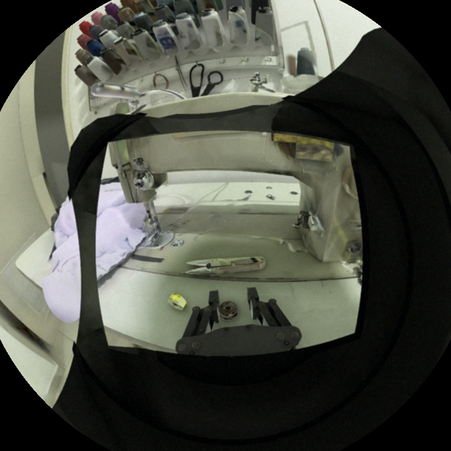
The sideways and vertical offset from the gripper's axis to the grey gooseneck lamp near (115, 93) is 16.2 cm to the left and 24.9 cm up.
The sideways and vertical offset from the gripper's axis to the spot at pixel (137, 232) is 17.4 cm to the left and 0.9 cm up.
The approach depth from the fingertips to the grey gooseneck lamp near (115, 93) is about 7.9 cm.
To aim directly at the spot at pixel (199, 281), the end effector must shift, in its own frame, down.
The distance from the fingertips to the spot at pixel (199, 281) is 6.7 cm.
